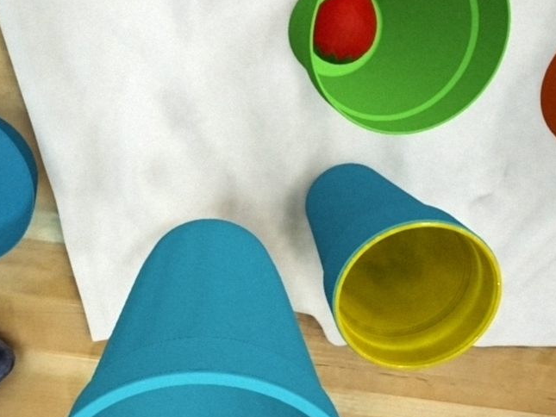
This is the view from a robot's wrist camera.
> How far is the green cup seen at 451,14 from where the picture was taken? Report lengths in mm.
284
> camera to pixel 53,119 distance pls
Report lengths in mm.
360
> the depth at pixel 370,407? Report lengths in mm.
499
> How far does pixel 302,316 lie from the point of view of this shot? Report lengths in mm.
458
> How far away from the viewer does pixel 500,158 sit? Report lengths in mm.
421
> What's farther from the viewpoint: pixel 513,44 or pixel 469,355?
pixel 469,355
